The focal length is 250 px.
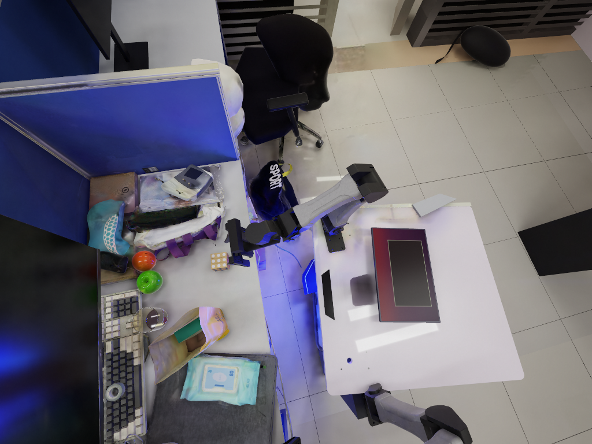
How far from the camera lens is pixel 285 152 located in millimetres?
2024

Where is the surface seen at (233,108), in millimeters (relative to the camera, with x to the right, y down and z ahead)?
(-240, -432, 972)

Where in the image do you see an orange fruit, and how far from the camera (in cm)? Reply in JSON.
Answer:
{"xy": [145, 258], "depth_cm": 89.3}

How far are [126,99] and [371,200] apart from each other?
29.64 inches

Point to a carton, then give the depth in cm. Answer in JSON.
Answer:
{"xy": [124, 183], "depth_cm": 102.2}

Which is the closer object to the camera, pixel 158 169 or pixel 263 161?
pixel 158 169

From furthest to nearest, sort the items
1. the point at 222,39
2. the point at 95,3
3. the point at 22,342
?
the point at 222,39
the point at 95,3
the point at 22,342

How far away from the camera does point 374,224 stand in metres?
1.08

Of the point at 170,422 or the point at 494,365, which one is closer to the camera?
the point at 170,422

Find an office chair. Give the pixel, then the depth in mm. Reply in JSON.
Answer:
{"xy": [278, 101], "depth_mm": 1399}

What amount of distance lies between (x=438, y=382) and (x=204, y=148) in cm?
121.9

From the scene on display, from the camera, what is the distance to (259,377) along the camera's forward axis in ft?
2.76

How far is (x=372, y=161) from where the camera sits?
2060 mm

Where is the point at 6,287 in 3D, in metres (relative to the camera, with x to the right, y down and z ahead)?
(-0.558, 0.126, 0.491)

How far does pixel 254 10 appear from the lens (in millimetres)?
1844

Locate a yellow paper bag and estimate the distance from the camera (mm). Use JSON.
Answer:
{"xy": [217, 326], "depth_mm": 772}

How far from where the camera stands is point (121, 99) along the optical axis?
72.7 cm

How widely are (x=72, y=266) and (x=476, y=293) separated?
136.1cm

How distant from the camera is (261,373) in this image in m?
0.85

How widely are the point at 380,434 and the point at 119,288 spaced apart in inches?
62.43

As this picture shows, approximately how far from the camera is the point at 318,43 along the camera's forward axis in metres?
1.42
